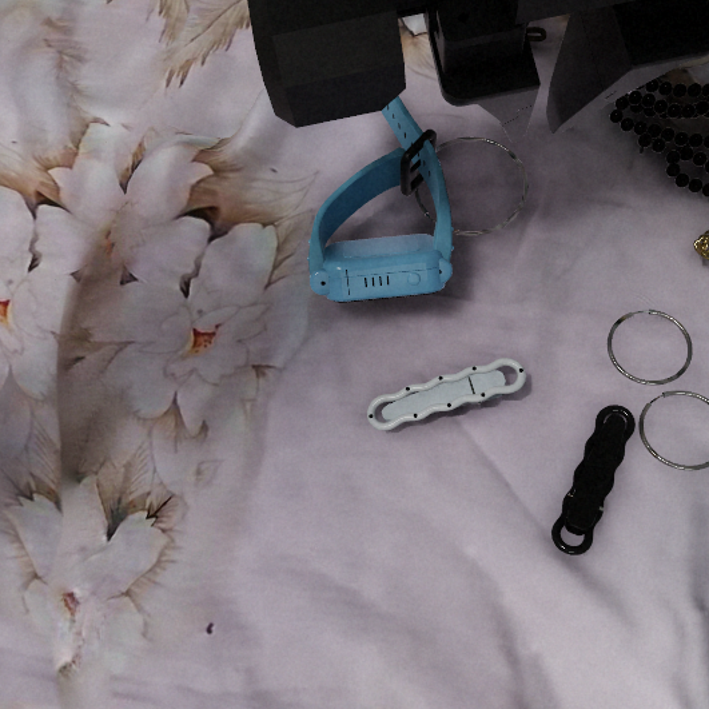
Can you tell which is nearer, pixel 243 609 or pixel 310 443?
pixel 243 609

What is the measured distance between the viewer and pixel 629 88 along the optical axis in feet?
0.792

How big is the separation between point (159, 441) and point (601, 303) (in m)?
0.189

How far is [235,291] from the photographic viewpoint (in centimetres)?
31.2

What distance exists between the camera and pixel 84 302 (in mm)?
305

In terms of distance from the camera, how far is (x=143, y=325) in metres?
0.304

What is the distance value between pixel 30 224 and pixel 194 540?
0.162m

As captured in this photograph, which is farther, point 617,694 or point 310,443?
point 310,443

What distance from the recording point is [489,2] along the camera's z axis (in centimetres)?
20.8

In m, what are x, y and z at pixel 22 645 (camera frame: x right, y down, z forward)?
(-0.122, 0.107, 0.265)

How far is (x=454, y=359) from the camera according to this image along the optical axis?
0.966 feet

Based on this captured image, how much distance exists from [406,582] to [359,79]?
169 millimetres

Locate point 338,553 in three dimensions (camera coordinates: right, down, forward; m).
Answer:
(-0.006, 0.074, 0.264)

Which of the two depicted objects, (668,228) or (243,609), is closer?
(243,609)

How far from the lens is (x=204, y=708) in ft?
0.800

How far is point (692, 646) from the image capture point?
233 millimetres

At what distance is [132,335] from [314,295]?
0.076m
